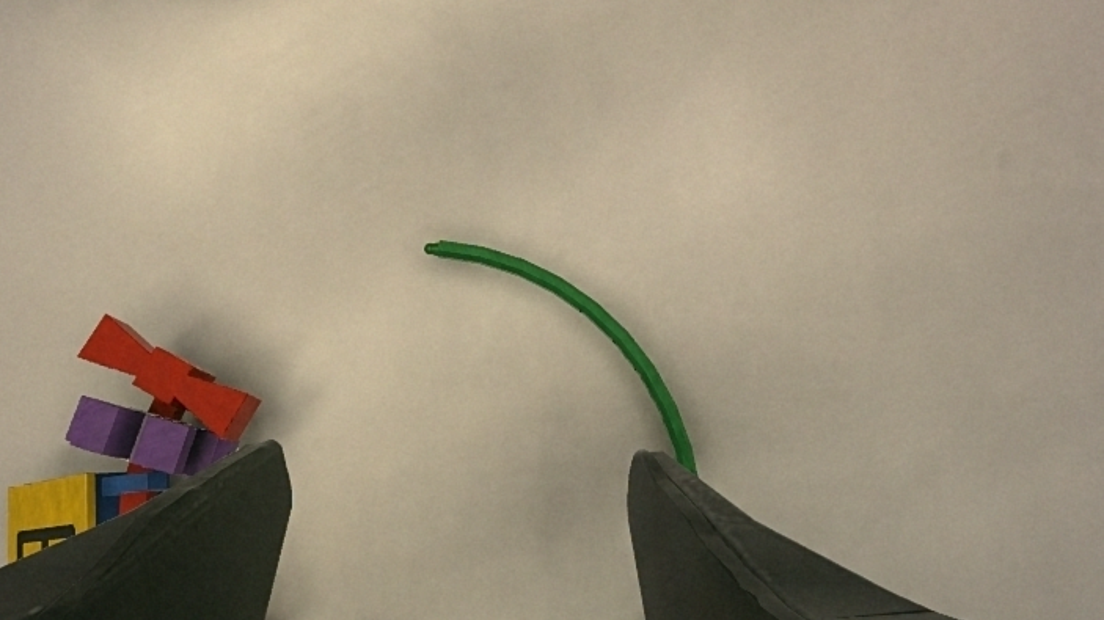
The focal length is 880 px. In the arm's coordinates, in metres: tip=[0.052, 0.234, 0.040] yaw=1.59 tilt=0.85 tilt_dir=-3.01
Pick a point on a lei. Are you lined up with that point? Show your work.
Lei: pixel (135, 441)
Spot straight below the gripper: (529, 389)
Gap right in the image ~ -0.100 m
Gap up in the image ~ -0.012 m
Image right, in the arm's axes = (cos(yaw), sin(yaw)) = (cos(1.59), sin(1.59)) = (-0.019, 1.000)
Image up, in the arm's axes = (-sin(yaw), cos(yaw)) = (-1.000, -0.019)
Move = gap right * image right + gap up * image up = -0.100 * (-0.019, 1.000) + (-0.012) * (-1.000, -0.019) = (0.014, -0.100) m
Target = tip + move = (0.052, 0.234) + (0.014, -0.100) = (0.066, 0.134) m
Length of the move = sqrt(0.014**2 + (-0.100)**2) = 0.101 m
Lined up (within 0.02 m)? 0.101 >= 0.02, so no
